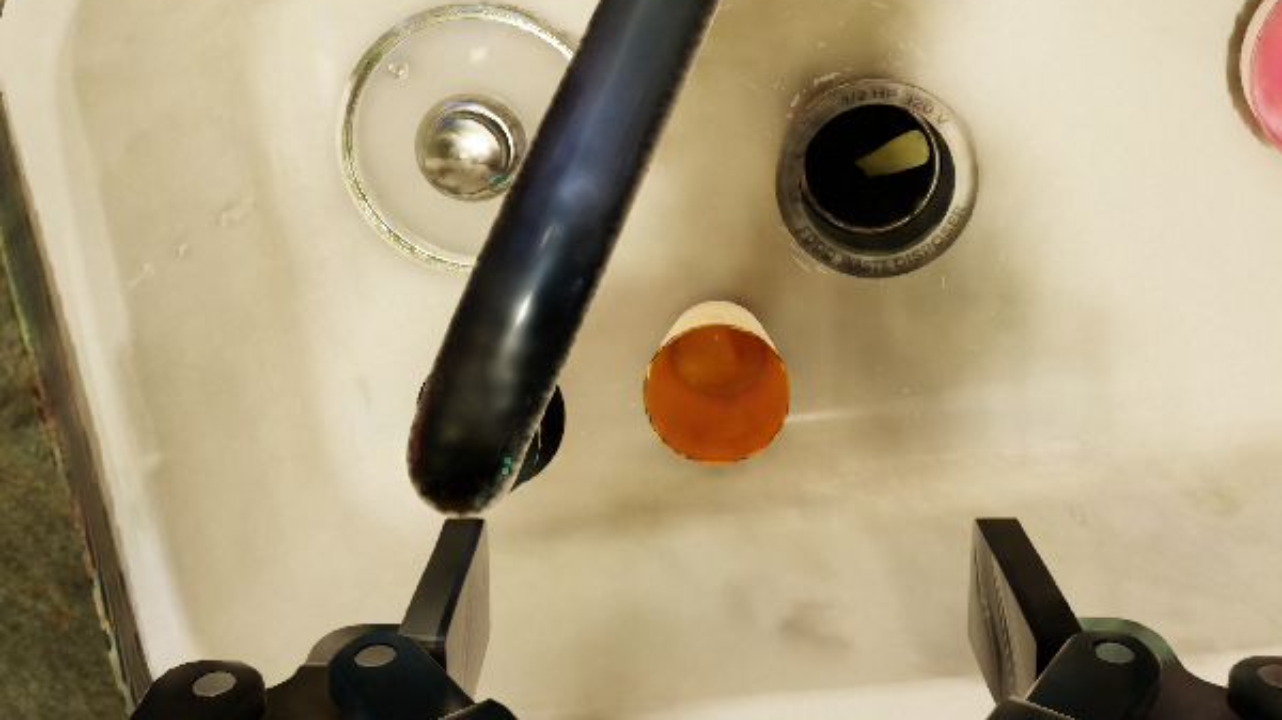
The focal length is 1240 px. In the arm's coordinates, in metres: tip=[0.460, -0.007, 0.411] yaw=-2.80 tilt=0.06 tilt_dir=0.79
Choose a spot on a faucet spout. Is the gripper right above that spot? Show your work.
Faucet spout: pixel (614, 139)
Spot straight below the gripper: (744, 99)
Gap right in the picture ~ -0.021 m
Gap up in the picture ~ 0.067 m (as if seen from straight overhead; perspective puts the point's pixel below the landing spot)
Picture right, in the arm's axes = (cos(yaw), sin(yaw)) = (cos(-2.80), sin(-2.80)) = (-0.942, -0.335)
Picture up, in the arm's axes = (-sin(yaw), cos(yaw)) = (0.335, -0.942)
Move = gap right * picture right + gap up * picture up = -0.021 * (-0.942, -0.335) + 0.067 * (0.335, -0.942) = (0.042, -0.056) m
Target = tip + move = (0.460, -0.007) + (0.042, -0.056) = (0.502, -0.063) m
Distance to move = sqrt(0.042**2 + (-0.056)**2) = 0.070 m
Lined up (within 0.02 m)? 0.070 >= 0.02, so no
